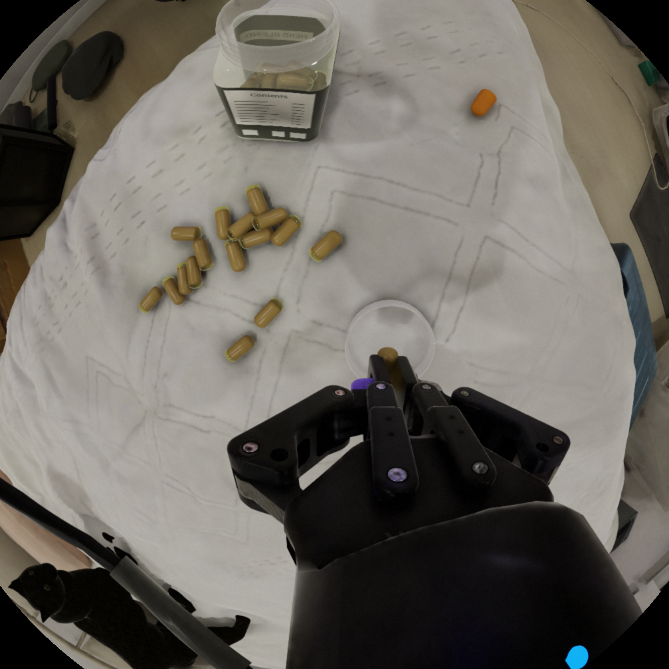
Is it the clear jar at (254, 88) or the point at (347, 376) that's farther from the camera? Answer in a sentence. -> The point at (347, 376) is deeper.
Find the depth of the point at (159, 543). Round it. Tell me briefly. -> Approximately 32cm.
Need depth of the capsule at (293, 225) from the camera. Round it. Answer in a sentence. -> It's about 20cm away.
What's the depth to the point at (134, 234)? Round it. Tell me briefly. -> 20cm from the camera.
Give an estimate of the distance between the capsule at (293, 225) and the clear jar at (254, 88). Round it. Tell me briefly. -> Looks like 11cm.
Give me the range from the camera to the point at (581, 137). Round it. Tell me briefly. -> 67cm.
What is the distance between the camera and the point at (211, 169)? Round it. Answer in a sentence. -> The camera is 20cm from the point at (211, 169).
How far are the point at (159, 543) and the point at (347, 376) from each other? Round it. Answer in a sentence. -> It's about 44cm.
